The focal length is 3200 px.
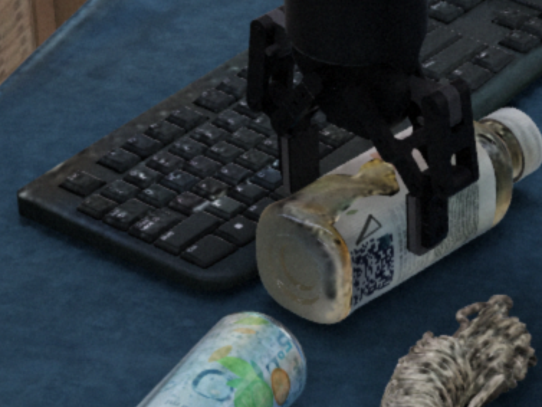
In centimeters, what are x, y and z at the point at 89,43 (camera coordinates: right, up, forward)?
(-11.2, 9.9, 198.8)

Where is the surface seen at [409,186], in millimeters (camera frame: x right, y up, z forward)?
(72, 9, 1670)

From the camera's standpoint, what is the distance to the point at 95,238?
5.832 feet

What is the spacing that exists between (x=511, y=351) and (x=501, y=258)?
0.449 feet

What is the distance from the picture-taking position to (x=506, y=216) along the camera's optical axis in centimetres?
180.1

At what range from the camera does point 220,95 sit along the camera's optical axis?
1.884 meters

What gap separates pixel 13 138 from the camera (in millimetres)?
1893

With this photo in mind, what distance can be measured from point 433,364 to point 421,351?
1.4 cm

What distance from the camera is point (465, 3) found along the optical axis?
6.469 feet

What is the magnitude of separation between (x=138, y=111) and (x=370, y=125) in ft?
0.925

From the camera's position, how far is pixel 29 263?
1777 mm

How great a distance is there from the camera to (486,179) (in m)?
1.748

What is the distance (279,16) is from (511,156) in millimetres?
165

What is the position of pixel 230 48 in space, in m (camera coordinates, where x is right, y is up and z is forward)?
(-0.025, 0.096, 1.977)

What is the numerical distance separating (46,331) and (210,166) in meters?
0.160

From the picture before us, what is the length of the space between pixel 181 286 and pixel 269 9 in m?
0.319

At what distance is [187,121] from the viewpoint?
1.861m

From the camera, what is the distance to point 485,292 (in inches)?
68.35
